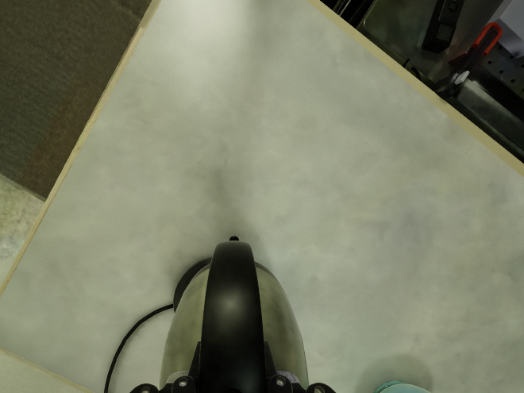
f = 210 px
To reach the black power cord, the hand has to go left.
The gripper's remaining advance to be level with the black power cord is 20.0 cm.
